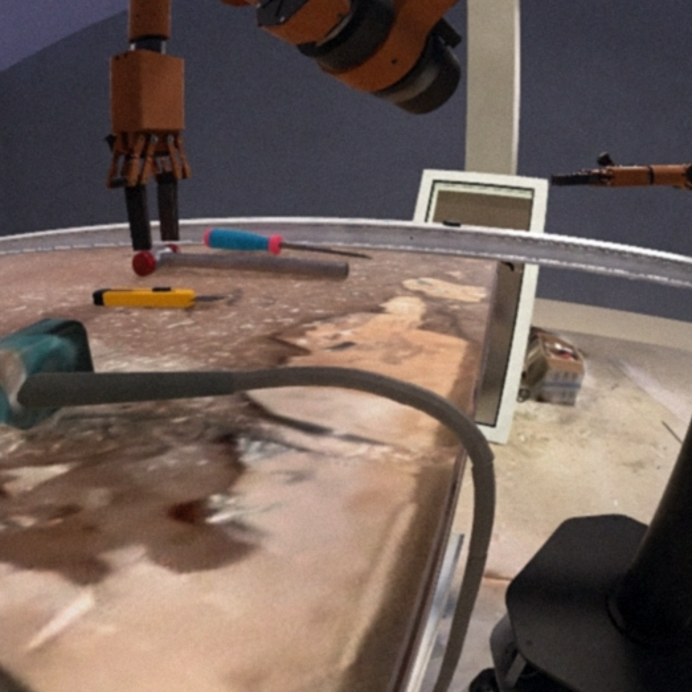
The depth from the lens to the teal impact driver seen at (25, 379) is 20.6 centimetres.
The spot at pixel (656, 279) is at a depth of 58.9 centimetres.
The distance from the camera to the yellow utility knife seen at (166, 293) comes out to 42.6 centimetres.
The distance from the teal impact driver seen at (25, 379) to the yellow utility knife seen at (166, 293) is 22.9 centimetres.
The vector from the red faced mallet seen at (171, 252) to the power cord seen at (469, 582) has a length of 54.4 centimetres.
